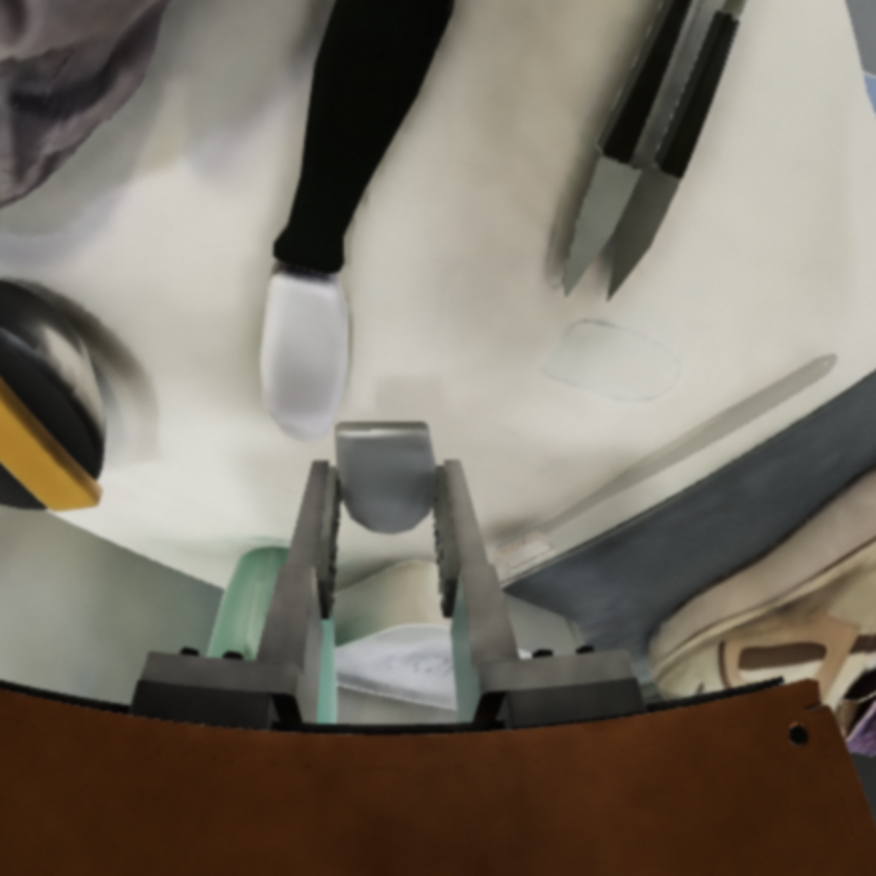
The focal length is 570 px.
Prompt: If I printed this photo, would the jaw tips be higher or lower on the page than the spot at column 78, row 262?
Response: Lower.

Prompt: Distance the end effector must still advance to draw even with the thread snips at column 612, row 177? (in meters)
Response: 0.028 meters.

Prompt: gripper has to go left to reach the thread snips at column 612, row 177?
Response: No.

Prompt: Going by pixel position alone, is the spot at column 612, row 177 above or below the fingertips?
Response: Above.

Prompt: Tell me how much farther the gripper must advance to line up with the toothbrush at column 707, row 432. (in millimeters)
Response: 48 millimeters.

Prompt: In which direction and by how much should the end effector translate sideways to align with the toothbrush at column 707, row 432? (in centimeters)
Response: Right: 12.8 centimeters.

